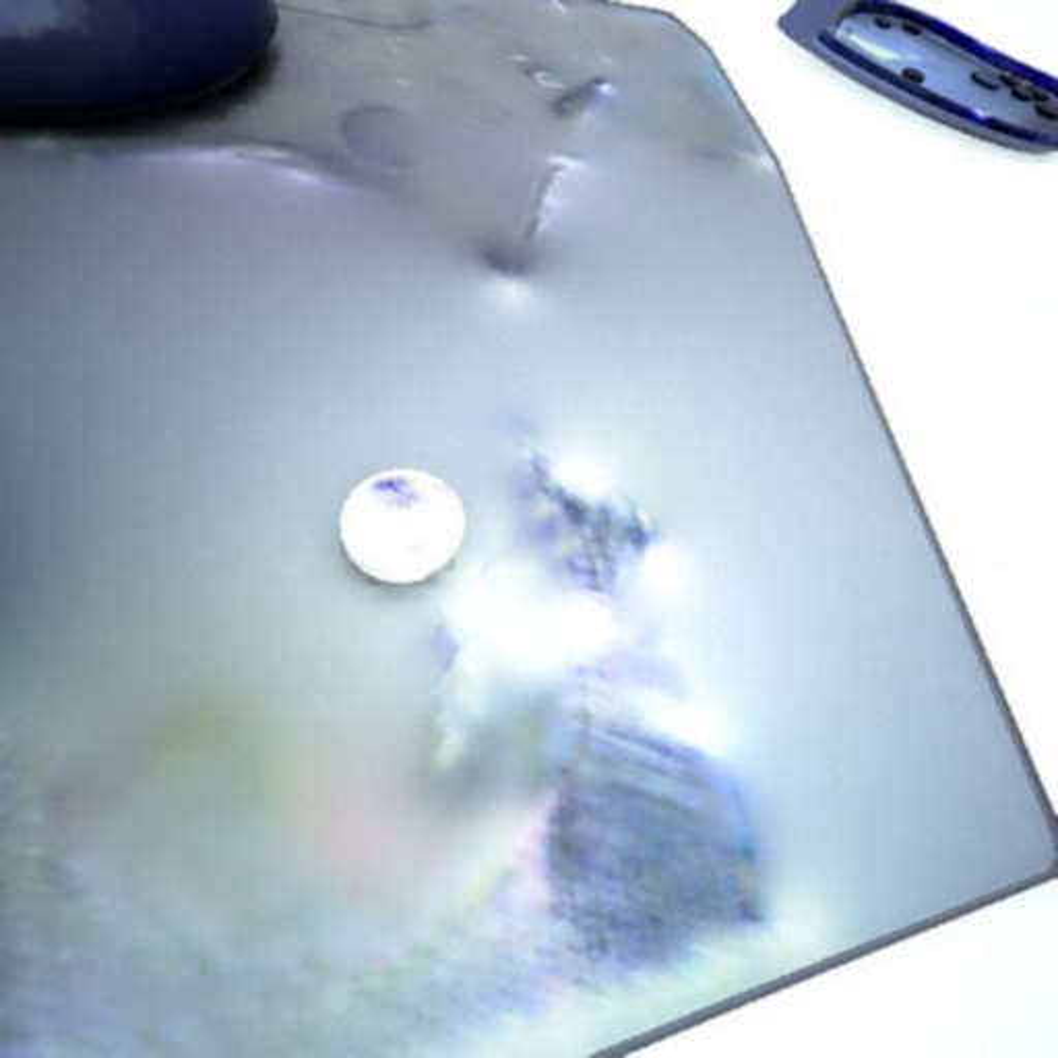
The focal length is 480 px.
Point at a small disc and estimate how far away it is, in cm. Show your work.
Position in the image: (393, 538)
Endpoints: (341, 525), (464, 525)
Size in the image = 464 - 341 = 123 px
Real size ≈ 2.0 cm
Depth = focal length × real size / size in the image = 480 × 2.0 / 123 = 7.8 cm
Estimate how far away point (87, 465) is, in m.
0.080
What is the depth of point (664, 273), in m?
0.134
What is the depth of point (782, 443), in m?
0.112
